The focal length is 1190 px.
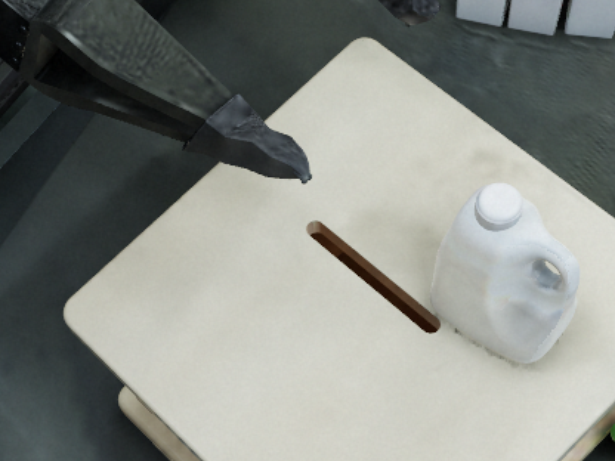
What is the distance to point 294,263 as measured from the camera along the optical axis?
397mm

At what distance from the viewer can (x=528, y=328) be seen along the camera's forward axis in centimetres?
36.1

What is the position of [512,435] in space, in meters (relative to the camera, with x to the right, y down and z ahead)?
(0.062, 0.062, 0.368)

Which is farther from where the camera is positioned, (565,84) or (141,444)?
(565,84)

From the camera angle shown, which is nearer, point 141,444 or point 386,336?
point 386,336

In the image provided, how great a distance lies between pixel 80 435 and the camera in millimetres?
490

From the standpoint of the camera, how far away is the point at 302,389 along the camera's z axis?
1.241 ft

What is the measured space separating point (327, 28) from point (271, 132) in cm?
27.0

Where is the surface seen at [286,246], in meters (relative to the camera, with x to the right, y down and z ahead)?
(-0.007, 0.005, 0.400)

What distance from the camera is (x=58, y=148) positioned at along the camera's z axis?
0.55 meters

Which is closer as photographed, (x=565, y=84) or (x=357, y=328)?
(x=357, y=328)

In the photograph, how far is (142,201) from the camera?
0.54 meters

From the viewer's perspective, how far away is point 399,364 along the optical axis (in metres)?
0.38

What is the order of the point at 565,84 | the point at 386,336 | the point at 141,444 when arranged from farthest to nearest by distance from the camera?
the point at 565,84
the point at 141,444
the point at 386,336

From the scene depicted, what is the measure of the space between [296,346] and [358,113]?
0.290 ft

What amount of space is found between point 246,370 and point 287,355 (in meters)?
0.01

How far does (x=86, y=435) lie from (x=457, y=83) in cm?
22.8

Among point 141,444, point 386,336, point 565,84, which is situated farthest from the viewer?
point 565,84

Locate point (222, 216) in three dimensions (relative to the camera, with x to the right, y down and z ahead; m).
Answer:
(-0.029, -0.005, 0.406)

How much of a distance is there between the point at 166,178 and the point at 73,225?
4.8 cm

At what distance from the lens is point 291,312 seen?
390mm

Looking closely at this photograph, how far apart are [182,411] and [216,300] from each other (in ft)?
0.13

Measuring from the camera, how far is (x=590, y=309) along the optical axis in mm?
384
